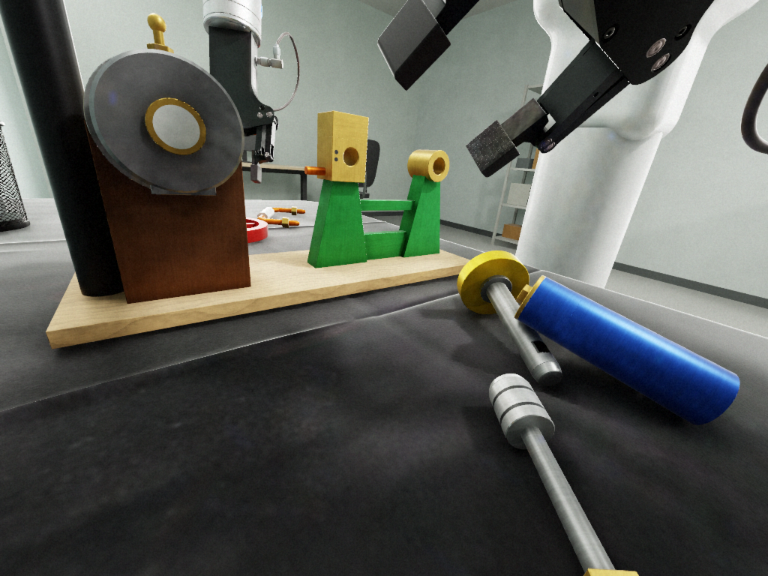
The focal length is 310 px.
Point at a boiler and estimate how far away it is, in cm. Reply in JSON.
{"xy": [192, 114], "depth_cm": 13.5}
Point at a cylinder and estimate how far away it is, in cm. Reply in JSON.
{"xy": [653, 364], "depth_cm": 13.6}
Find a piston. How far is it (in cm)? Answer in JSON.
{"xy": [521, 418], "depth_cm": 11.2}
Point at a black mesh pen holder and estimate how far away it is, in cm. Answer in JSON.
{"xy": [16, 219], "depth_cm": 33.1}
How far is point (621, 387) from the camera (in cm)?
16.3
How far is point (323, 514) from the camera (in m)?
0.092
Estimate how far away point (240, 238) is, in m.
0.197
